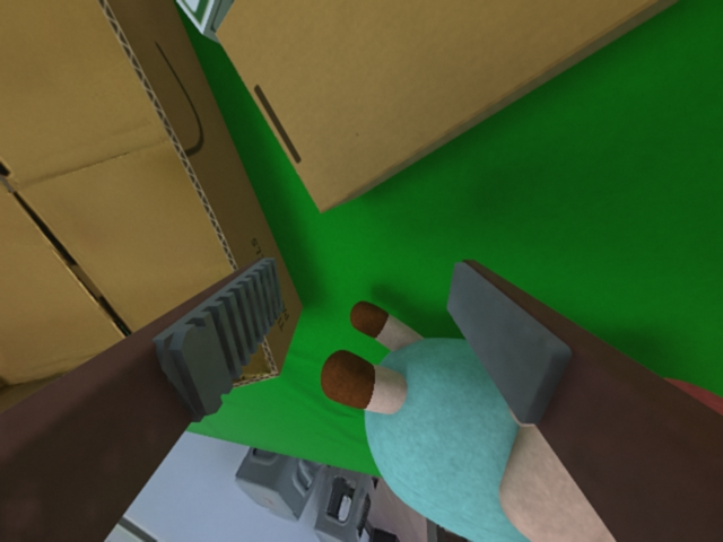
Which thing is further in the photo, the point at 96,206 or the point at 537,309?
the point at 96,206

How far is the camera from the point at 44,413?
23mm

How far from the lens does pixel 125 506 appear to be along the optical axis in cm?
3.0

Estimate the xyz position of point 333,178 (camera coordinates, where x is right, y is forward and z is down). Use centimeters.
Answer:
(-1.2, 9.4, -4.0)

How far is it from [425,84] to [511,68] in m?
0.024

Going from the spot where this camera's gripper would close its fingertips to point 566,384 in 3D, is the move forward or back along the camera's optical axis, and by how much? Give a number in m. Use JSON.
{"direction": "back", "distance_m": 0.041}

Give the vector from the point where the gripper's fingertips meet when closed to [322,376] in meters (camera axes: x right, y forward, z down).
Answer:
(-0.020, 0.031, 0.047)

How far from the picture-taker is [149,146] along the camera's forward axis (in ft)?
0.519

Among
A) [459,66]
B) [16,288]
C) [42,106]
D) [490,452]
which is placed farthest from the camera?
[16,288]

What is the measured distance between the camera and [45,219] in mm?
171

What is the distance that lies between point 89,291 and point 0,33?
0.588ft

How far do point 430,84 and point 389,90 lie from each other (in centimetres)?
1.4

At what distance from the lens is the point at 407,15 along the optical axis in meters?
0.065

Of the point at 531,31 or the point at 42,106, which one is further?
the point at 42,106

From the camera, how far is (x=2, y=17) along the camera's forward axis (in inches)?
5.13

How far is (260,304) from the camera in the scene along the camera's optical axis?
0.201 feet

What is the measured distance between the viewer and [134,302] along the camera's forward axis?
0.663ft

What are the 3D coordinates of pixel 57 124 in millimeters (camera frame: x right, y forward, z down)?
(-215, 152, -103)

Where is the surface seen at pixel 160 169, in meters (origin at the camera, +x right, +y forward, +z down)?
(-0.151, 0.161, -0.076)

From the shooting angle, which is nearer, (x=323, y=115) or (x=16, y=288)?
(x=323, y=115)

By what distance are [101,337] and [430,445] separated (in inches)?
12.25

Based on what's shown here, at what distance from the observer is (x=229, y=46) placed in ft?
0.275

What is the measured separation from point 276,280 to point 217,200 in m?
0.085

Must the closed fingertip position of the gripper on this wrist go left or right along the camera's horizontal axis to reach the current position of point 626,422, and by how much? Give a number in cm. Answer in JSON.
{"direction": "right", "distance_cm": 3.2}

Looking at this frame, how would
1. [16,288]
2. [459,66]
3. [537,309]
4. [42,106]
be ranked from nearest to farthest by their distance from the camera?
[537,309] < [459,66] < [42,106] < [16,288]

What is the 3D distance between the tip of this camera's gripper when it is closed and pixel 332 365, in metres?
0.053

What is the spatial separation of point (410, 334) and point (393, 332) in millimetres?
13
